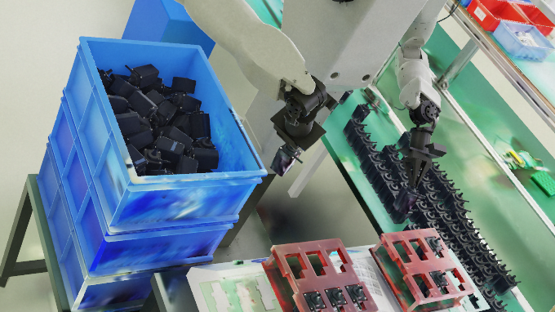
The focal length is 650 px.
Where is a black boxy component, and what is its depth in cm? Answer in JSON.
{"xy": [148, 78], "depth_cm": 169.0}
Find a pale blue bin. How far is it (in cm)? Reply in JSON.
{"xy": [531, 46], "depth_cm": 223.3}
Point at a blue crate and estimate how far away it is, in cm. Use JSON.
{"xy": [113, 187], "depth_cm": 144.0}
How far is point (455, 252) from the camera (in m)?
2.10
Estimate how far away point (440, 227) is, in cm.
220.8
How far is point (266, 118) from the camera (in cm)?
203.1
